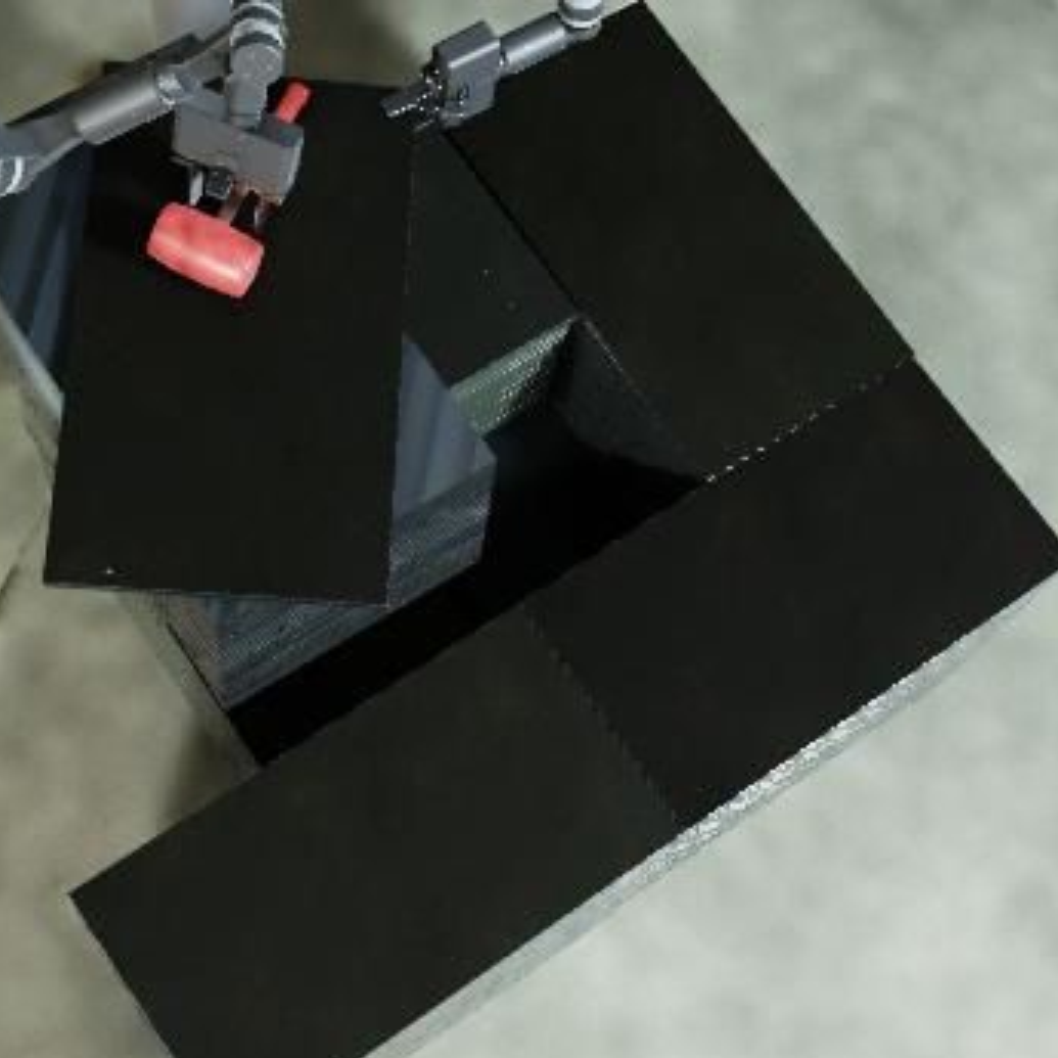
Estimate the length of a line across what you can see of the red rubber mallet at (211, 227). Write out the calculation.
Real size ≈ 12.5 cm
Edge pixels: (167, 205), (263, 253)
Size in the image = √((263 − 167)² + (253 − 205)²) = 107 px
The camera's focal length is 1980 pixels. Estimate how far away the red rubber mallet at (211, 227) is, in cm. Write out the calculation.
Distance from the camera = focal length × real size ÷ size in the image = 1980 × 12.5 ÷ 107 = 231.3 cm
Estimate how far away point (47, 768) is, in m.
3.101
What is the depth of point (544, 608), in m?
2.640
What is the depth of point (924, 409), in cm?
280.0
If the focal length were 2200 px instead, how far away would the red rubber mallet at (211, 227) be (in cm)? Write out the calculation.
Distance from the camera = focal length × real size ÷ size in the image = 2200 × 12.5 ÷ 107 = 257.0 cm
